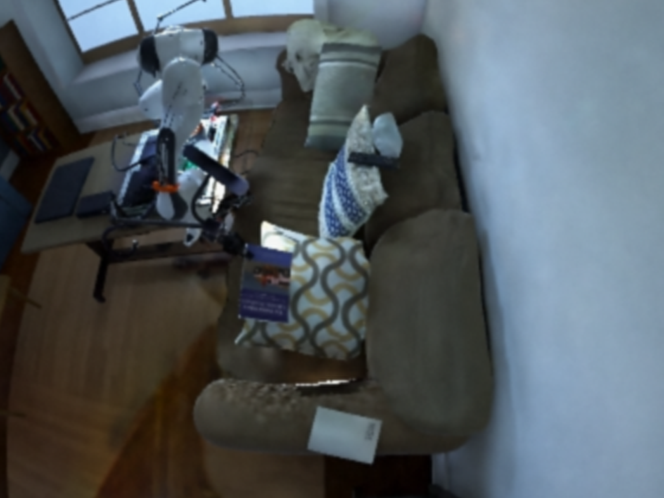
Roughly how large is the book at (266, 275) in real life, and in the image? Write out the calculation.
True span ≈ 23.5 cm
Edge pixels: (263, 321), (268, 247)
Apparent span = sqrt((268 - 263)^2 + (321 - 247)^2) = 74 px
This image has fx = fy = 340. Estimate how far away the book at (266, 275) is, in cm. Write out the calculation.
Depth = focal length * true span / apparent span = 340 * 23.5 / 74 = 108.0 cm
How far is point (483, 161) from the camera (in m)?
1.05
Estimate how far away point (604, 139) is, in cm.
46.4
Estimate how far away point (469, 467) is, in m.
1.07
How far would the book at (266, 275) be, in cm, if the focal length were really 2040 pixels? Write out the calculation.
Depth = focal length * true span / apparent span = 2040 * 23.5 / 74 = 647.8 cm
